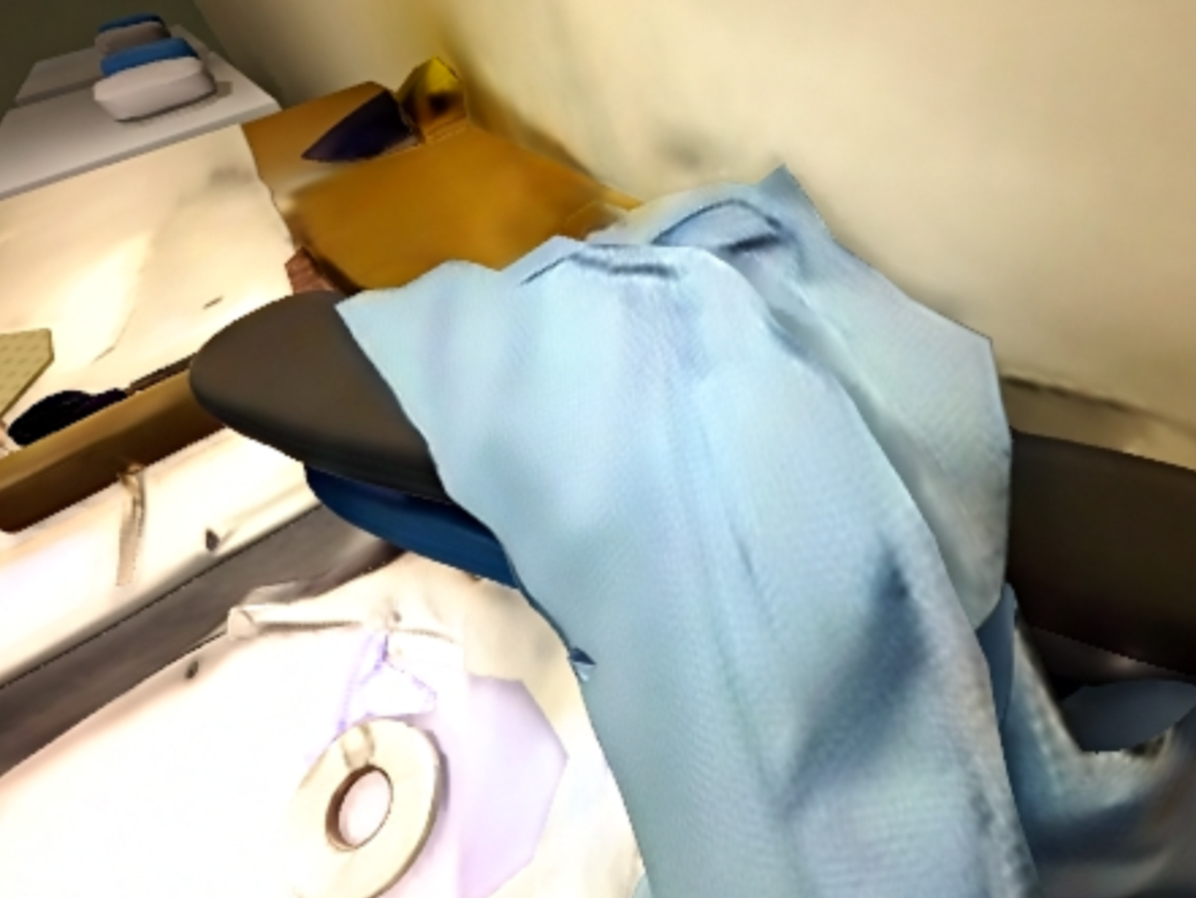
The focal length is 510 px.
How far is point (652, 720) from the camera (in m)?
0.168
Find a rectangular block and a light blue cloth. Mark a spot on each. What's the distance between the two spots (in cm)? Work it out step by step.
Rectangular block: at (134, 424), depth ≈ 46.0 cm
Light blue cloth: at (703, 587), depth ≈ 17.2 cm
Gap across the image ≈ 49.1 cm
Depth gap = 46.0 - 17.2 = 28.8 cm
Total distance = √(gap across the image² + depth gap²) = √(49.1² + 28.8²) = 56.9 cm
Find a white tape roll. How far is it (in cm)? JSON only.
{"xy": [408, 771], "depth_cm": 31.4}
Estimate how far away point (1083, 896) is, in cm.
16.6
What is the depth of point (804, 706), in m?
0.143
